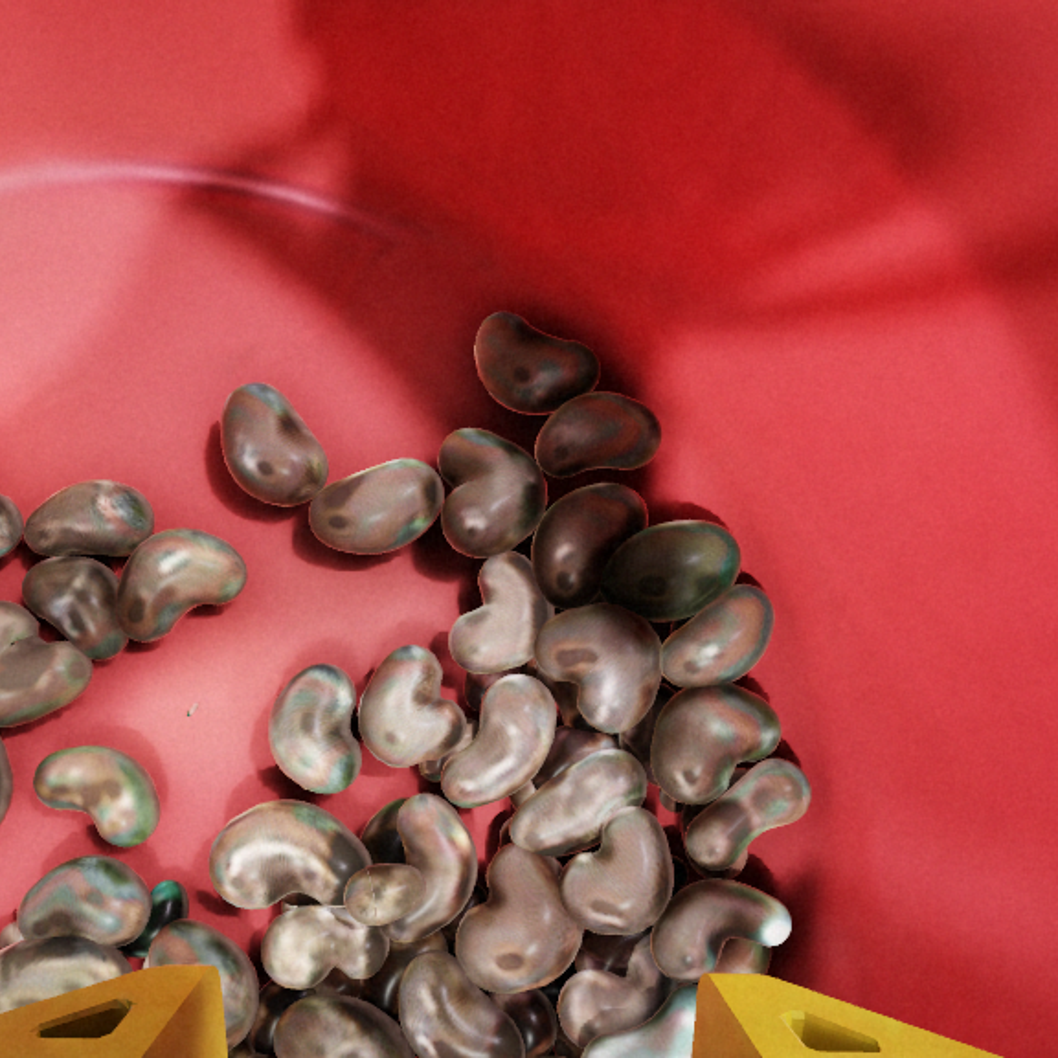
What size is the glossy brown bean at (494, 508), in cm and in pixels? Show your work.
Actual size ≈ 3.0 cm
Opposite edges: (489, 431), (497, 554)
Size in pixels = √((497 − 489)² + (554 − 431)²) = 123 px
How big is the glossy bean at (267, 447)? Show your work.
Actual size ≈ 3.2 cm
Opposite edges: (229, 394), (305, 501)
Size in pixels = √((305 − 229)² + (501 − 394)²) = 131 px
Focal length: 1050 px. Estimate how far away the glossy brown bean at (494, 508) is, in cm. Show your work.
Distance from the camera = focal length × actual size ÷ size in pixels = 1050 × 3.0 ÷ 123 = 25.6 cm
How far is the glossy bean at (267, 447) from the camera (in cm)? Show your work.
Distance from the camera = focal length × actual size ÷ size in pixels = 1050 × 3.2 ÷ 131 = 25.6 cm
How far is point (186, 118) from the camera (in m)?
0.27
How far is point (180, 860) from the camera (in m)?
0.25
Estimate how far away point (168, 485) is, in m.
0.27
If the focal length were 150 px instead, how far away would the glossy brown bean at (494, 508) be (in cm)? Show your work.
Distance from the camera = focal length × actual size ÷ size in pixels = 150 × 3.0 ÷ 123 = 3.7 cm
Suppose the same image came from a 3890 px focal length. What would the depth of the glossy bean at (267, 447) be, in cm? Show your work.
Distance from the camera = focal length × actual size ÷ size in pixels = 3890 × 3.2 ÷ 131 = 95.0 cm
